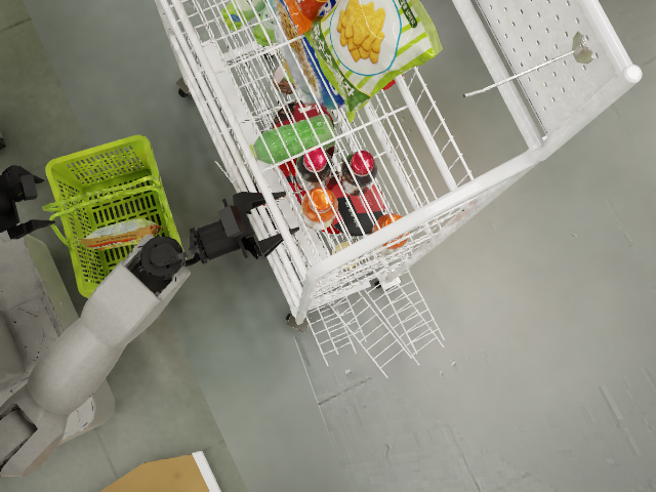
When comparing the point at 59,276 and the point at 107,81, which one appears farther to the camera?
the point at 107,81

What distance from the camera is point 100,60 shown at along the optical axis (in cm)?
206.4

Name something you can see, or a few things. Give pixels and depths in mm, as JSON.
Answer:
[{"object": "snack rack", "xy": [559, 121], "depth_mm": 726}, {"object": "snack bag", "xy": [124, 234], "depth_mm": 1795}, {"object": "lime green basket", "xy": [65, 172], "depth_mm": 1888}, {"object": "green chips bag", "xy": [375, 56], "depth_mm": 1007}]

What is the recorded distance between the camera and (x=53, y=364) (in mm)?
1245

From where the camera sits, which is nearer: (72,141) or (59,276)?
(59,276)

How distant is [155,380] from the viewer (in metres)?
1.944

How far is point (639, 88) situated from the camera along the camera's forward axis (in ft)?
6.958

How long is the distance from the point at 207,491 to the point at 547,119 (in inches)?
56.94

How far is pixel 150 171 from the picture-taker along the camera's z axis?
201.9 cm

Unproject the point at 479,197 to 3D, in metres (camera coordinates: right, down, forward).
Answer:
(0.197, -0.064, 1.004)

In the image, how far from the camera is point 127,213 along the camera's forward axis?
200.5 cm

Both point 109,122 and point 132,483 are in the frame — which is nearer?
point 132,483

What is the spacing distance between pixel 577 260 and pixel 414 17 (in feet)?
4.111

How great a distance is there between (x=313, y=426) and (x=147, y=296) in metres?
0.862

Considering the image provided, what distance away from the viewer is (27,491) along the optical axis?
1.891 metres

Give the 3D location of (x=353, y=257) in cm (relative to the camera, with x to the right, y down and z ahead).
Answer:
(3.0, 1.4, 90.6)

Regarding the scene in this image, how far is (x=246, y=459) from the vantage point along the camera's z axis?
192.5cm

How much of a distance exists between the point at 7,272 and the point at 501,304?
1211 mm
